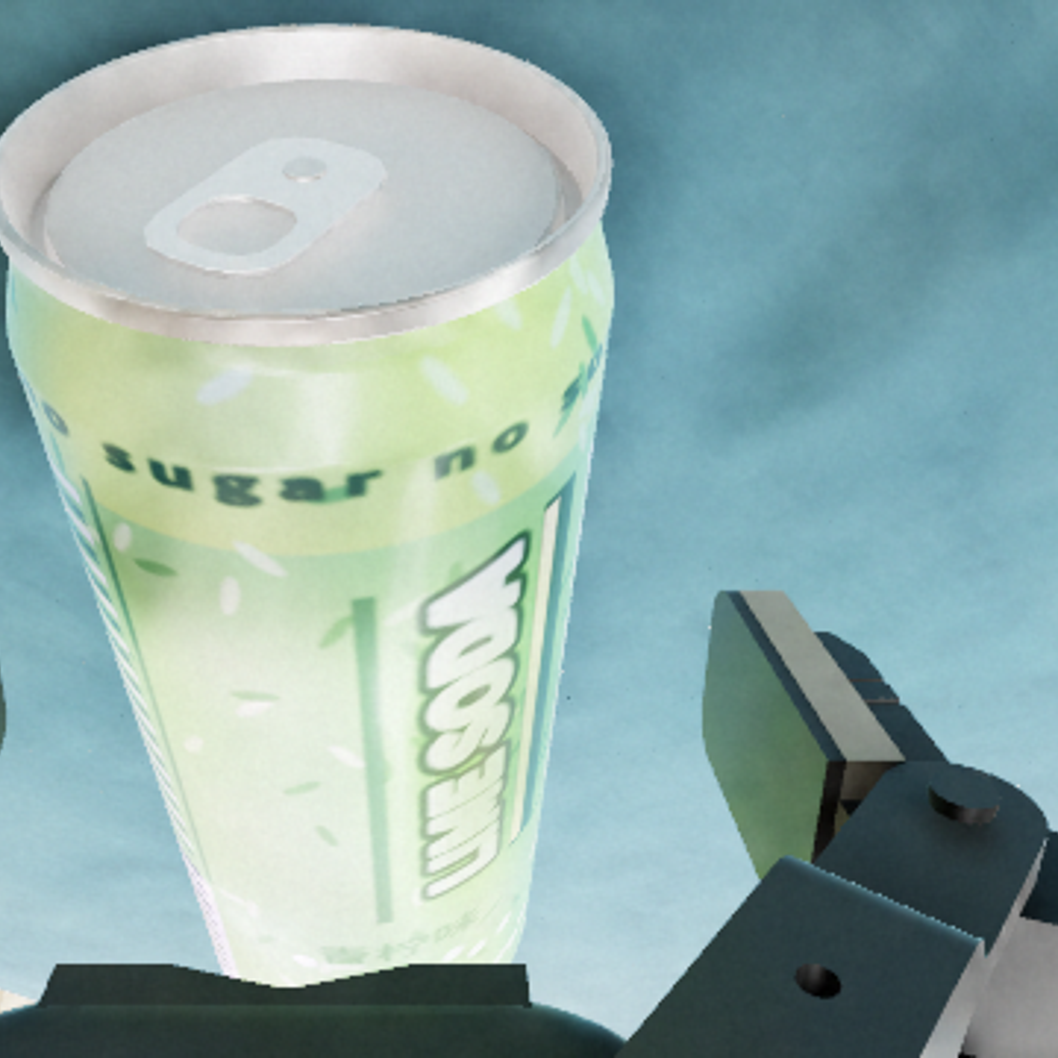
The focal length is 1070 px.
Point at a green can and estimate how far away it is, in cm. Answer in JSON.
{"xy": [342, 518], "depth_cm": 8.6}
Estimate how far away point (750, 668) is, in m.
0.112
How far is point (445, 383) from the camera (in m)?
0.082
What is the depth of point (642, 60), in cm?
11.6
